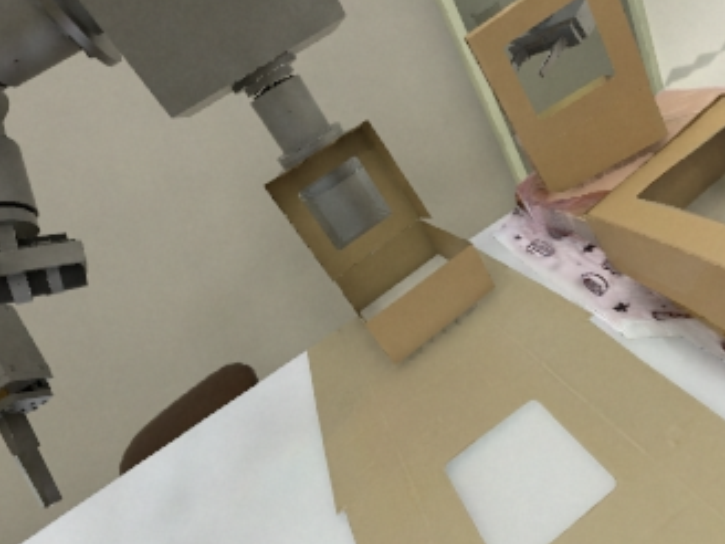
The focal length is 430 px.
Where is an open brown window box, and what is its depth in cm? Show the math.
Position in the image: (356, 213)
Opposite edges: (319, 150), (448, 325)
Span in pixels = sqrt((448 - 319)**2 + (325 - 150)**2) = 217 px
Real span ~ 29.5 cm
Distance = focal length * real span / span in pixels = 430 * 29.5 / 217 = 58.5 cm
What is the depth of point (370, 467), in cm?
39.9
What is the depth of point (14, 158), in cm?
64.5
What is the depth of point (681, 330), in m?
0.36
